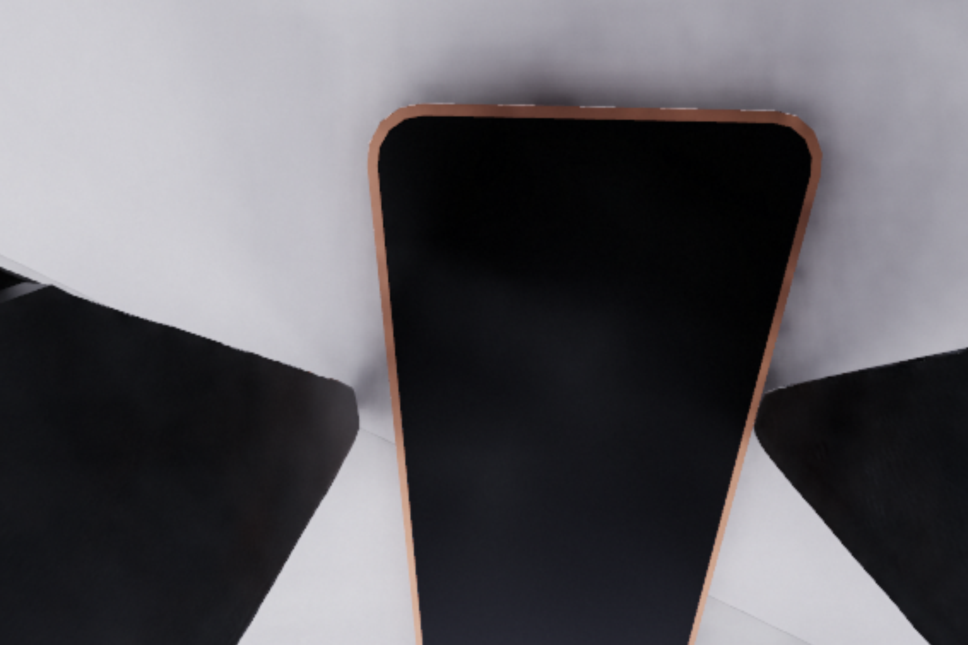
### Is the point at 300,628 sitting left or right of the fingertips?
left

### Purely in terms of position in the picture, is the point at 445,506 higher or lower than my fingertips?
lower

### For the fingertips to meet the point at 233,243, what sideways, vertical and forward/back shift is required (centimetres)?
left 7, up 3 and forward 1

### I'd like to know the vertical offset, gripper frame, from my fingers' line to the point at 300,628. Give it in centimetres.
down 9

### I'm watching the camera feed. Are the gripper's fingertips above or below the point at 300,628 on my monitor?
above

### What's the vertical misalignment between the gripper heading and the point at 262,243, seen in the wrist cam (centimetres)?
up 3

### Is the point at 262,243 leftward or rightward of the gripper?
left

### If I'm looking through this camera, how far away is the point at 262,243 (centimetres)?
8

